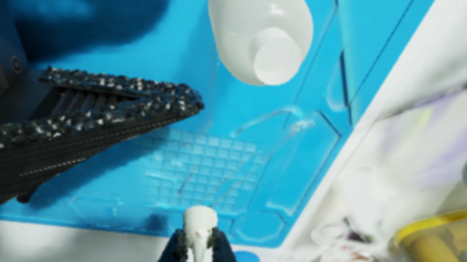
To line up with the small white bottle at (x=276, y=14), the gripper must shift right.
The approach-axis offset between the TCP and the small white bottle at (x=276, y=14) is 6 millimeters.
